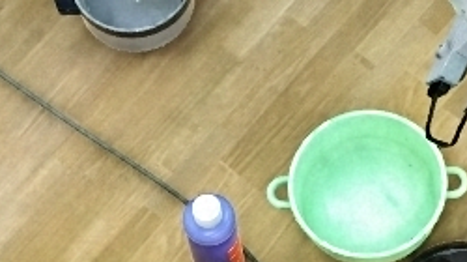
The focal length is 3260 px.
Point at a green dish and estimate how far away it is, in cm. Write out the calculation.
Location: (393, 171)
Edges: (311, 133), (425, 238)
Size in the image = √((425 - 311)² + (238 - 133)²) = 155 px
Physical size ≈ 15.7 cm
Distance from the camera = focal length · physical size / size in the image = 3260 · 15.7 / 155 = 330.2 cm
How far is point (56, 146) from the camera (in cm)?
324.3
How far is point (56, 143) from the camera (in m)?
3.244
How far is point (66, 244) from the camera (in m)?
3.209
